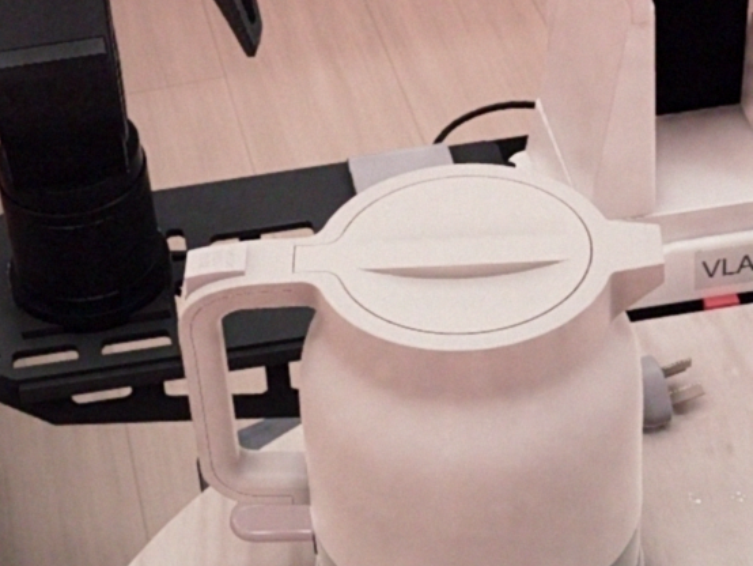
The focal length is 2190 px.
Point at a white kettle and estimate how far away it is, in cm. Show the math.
Pixel: (432, 334)
Edges: (187, 387), (641, 429)
Size in pixels = sqrt((641 - 187)**2 + (429 - 387)**2) = 456 px
Real size ~ 18.4 cm
Depth = focal length * real size / size in pixels = 2190 * 18.4 / 456 = 88.4 cm
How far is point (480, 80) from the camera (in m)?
2.629
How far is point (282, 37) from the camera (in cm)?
274.9
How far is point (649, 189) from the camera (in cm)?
112.3
